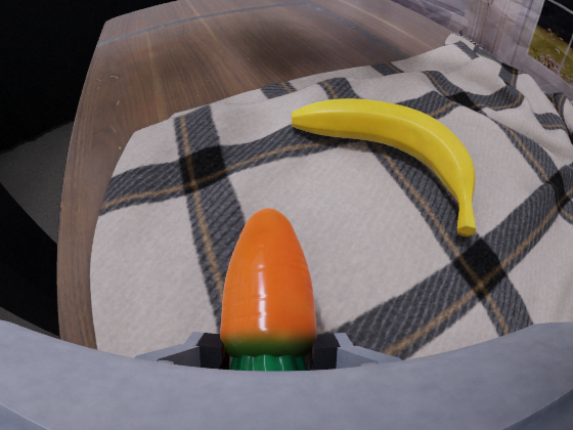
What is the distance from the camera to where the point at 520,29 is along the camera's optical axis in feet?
1.17

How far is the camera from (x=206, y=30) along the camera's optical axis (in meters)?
0.42

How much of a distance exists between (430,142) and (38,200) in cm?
184.0

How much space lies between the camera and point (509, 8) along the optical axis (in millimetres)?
350

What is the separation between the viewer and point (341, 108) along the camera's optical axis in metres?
0.22

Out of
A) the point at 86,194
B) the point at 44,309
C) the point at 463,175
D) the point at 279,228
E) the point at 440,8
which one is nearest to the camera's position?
the point at 279,228

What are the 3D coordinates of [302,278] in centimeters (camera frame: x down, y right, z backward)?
(2.5, 0.6, -11.3)

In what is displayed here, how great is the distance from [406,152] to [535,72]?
1.529 feet

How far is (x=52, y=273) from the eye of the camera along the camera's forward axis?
0.46 meters

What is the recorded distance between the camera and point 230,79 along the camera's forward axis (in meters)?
0.32

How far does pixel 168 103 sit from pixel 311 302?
27.4cm

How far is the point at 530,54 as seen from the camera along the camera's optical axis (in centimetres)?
36.8

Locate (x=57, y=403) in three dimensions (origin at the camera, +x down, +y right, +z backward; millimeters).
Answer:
(38, -43, -37)

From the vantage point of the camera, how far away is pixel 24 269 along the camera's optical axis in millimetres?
363

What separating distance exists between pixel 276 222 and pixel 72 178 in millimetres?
223

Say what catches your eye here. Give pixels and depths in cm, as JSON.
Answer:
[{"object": "yellow toy banana", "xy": [429, 136], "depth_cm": 20.7}, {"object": "orange toy carrot", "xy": [262, 274], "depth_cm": 10.7}]

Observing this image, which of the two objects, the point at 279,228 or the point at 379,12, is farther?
the point at 379,12

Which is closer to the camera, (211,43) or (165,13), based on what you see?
(211,43)
